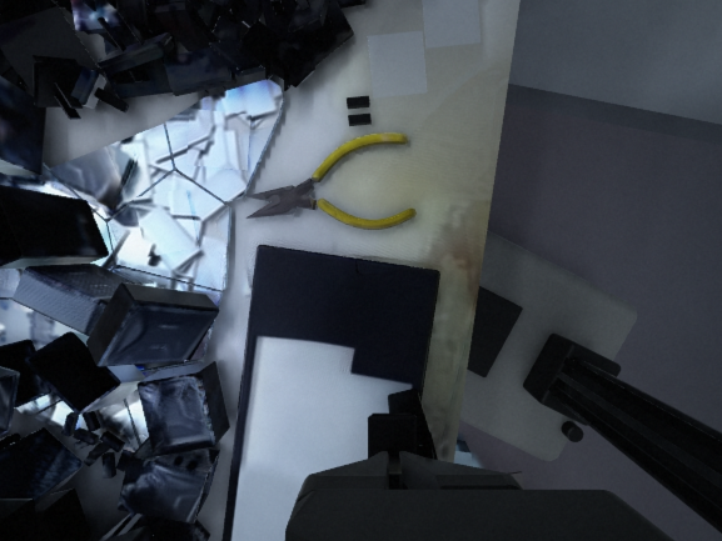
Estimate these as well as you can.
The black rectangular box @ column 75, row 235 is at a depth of 196 millimetres.
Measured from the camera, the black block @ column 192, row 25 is 180 millimetres away.
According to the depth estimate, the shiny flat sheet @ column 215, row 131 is 204 millimetres from the camera.
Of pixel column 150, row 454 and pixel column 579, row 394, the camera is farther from pixel column 579, row 394.
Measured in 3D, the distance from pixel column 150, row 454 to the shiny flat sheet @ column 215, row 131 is 225 millimetres.
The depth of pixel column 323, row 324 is 212 millimetres.
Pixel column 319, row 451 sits 219 millimetres from the camera.
